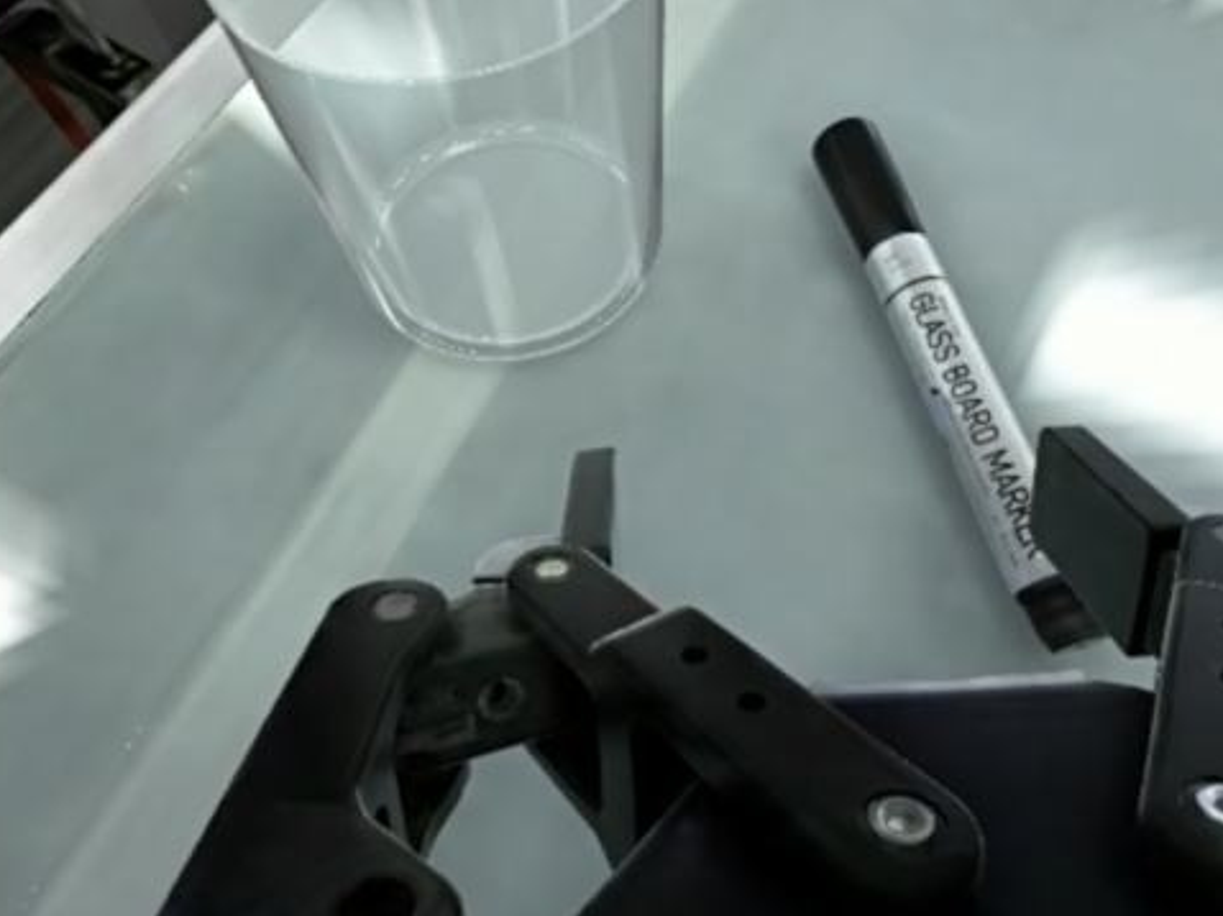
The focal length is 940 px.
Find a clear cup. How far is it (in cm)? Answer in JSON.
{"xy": [518, 170], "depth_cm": 16.5}
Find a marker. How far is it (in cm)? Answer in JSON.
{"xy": [945, 346], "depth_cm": 20.6}
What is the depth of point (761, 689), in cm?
8.7
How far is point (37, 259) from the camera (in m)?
0.242
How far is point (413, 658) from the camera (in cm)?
10.4
